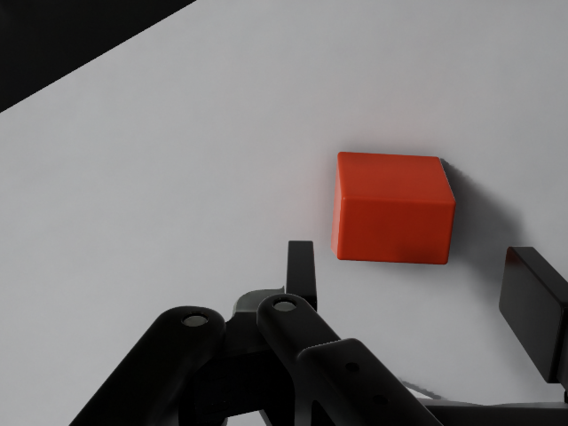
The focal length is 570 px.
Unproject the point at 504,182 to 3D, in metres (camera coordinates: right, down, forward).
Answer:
(0.088, -0.012, 0.224)

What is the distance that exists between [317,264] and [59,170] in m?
0.109

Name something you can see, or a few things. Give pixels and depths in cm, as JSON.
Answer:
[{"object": "red block", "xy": [398, 212], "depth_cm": 19.5}]

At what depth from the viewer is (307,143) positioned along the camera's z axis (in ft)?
0.724

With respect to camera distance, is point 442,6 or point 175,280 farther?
point 175,280

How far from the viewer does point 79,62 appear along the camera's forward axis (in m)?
1.249

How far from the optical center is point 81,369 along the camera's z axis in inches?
10.09

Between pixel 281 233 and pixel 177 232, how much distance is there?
4.2 cm

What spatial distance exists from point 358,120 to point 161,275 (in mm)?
104

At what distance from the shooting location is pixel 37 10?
1.217 metres

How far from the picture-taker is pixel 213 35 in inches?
8.21

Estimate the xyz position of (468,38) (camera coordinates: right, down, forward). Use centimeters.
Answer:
(6.7, -6.4, 20.6)

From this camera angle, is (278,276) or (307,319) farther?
(278,276)

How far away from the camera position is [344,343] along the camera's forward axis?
0.100m

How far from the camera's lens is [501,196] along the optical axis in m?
0.226

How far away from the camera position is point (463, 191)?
0.225 m

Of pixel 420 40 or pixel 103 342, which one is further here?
pixel 103 342

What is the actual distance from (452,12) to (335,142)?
0.063 meters
